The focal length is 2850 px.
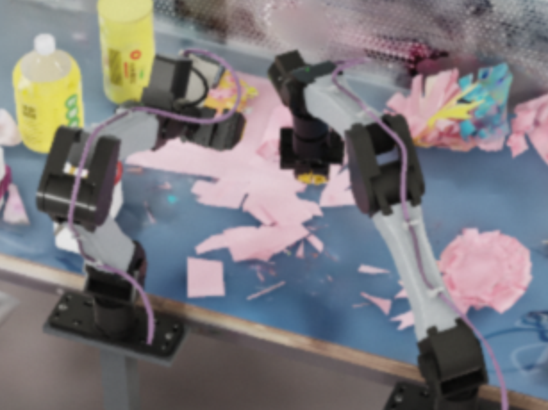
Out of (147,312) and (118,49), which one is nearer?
(147,312)

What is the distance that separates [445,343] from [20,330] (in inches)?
58.11

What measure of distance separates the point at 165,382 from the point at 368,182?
1257 millimetres

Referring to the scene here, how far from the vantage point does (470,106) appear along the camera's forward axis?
14.735ft

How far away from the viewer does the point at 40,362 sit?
5280 millimetres

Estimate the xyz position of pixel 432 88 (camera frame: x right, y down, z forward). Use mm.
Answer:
(254, -187, 4563)

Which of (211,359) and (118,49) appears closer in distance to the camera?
(118,49)

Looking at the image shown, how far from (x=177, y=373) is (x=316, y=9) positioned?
0.90m

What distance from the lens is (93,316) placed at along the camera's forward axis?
14.113 ft

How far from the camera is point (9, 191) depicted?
452.6cm

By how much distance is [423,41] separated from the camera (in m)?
4.63

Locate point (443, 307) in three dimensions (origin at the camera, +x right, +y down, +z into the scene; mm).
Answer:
(242, 147, 4070)

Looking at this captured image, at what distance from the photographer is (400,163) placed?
161.82 inches

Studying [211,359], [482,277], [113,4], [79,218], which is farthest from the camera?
[211,359]

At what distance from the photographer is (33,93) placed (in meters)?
4.51

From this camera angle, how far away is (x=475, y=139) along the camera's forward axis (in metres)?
4.55

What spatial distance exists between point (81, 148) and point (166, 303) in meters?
0.43

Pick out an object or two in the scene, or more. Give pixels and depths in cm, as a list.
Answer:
- yellow drink bottle (40, 75): 450.6 cm
- crumpled pink paper (547, 114): 452.6 cm
- pink paper clipping (270, 239): 443.3 cm
- crumpled turquoise paper (481, 131): 450.6 cm
